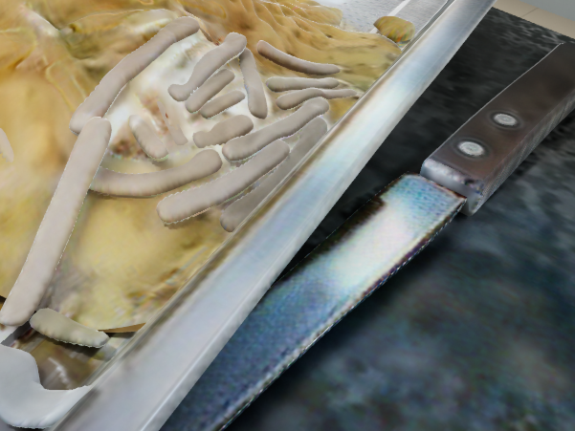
Distance of the pale wavy strip located at <5, 376> from the lens (centimetres)?
=> 11.3
what's the real distance the brown handled kitchen knife located at <515, 120> to the greyish beige food stick located at <259, 107>
Use centimetres.
=> 7.9
How far is the yellow brown food chunk located at <393, 30> from where the picture was taken (centimetres)?
=> 24.0
How far is the yellow brown food chunk located at <393, 30> away from the pale wavy strip located at <5, 376> (centimetres)?
=> 18.5
Is the distance from the camera to the brown handled kitchen knife located at <515, 120> greater than the distance to the greyish beige food stick located at <259, 107>? Yes or no?
=> Yes.
How far is point <431, 96> from point <419, 122> (centimetres)?
=> 1.9
Please compute the straight-line distance between point <435, 208> and point <61, 14>. Use centimetres.
=> 10.5
